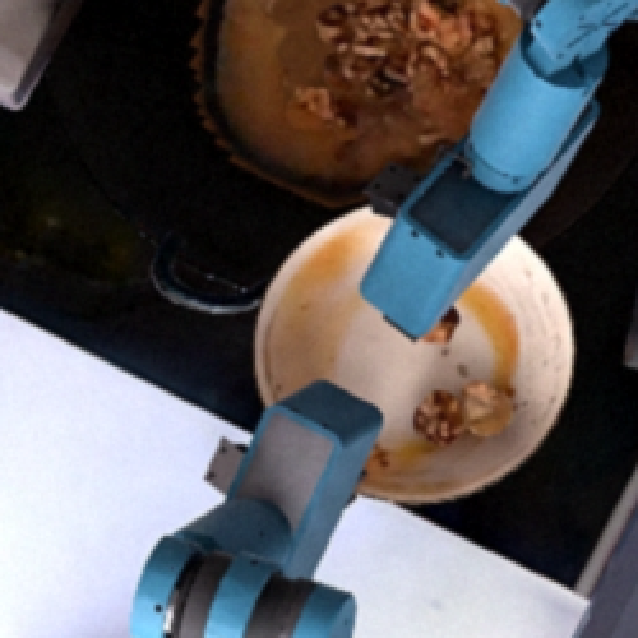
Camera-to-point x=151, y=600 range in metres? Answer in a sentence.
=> Point x=151, y=600 appears at a camera distance of 1.9 meters.
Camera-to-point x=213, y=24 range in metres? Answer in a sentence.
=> Point x=213, y=24 appears at a camera distance of 2.5 meters.
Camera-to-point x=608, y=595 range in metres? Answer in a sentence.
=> Point x=608, y=595 appears at a camera distance of 2.7 meters.
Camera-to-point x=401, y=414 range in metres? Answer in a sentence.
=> Point x=401, y=414 appears at a camera distance of 2.3 meters.
